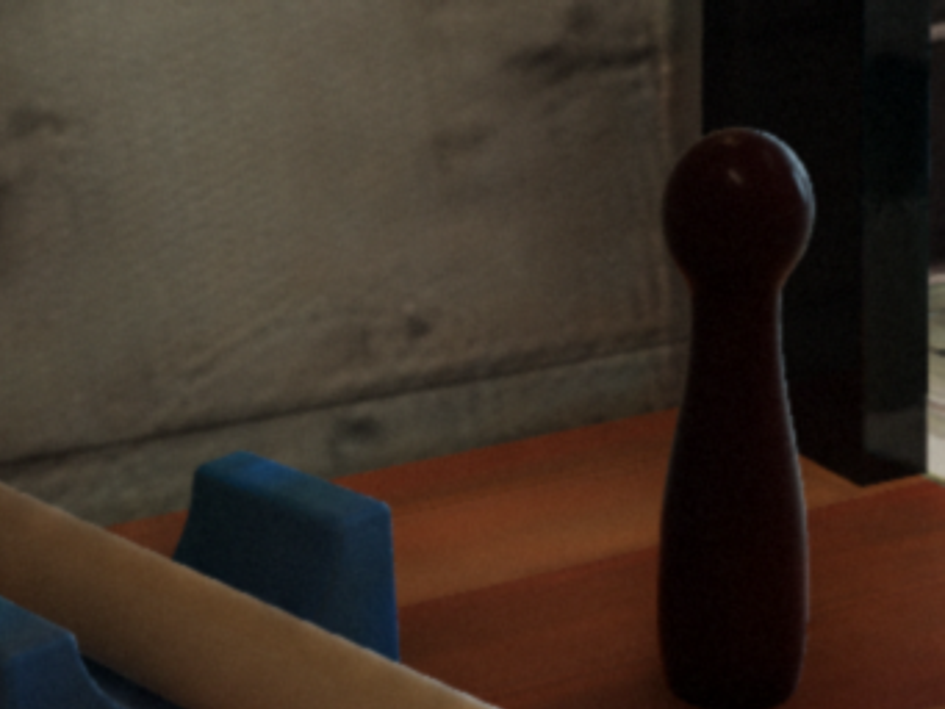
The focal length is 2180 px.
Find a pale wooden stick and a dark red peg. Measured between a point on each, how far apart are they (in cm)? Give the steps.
Pale wooden stick: at (209, 627), depth ≈ 25.2 cm
Dark red peg: at (721, 638), depth ≈ 27.1 cm
Gap in the image plane ≈ 6.4 cm
Depth gap = 27.1 - 25.2 = 1.9 cm
Straight-line distance = √(gap in the image plane² + depth gap²) = √(6.4² + 1.9²) = 6.7 cm
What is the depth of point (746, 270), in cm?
25.5
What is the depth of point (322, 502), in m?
0.274
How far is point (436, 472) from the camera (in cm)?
36.0
